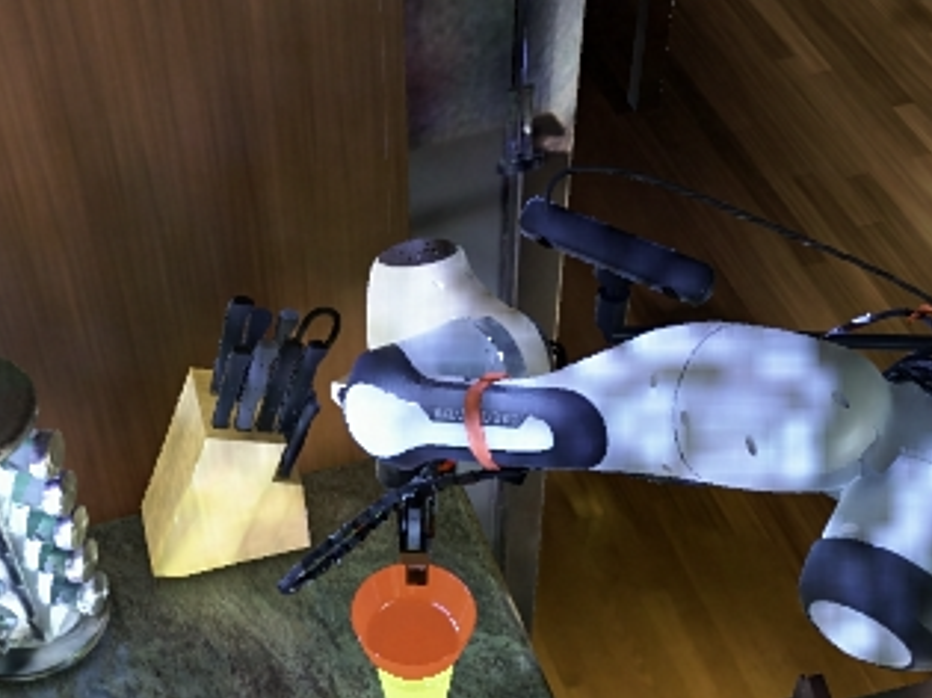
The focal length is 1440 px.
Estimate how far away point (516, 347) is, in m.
1.16
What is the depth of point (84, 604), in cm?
152.4
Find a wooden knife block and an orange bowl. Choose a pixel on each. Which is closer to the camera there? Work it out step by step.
Wooden knife block: pixel (211, 519), depth ~ 156.2 cm
Orange bowl: pixel (406, 631), depth ~ 141.9 cm
Comparison: 141.9 < 156.2
Closer: orange bowl
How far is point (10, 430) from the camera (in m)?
1.33
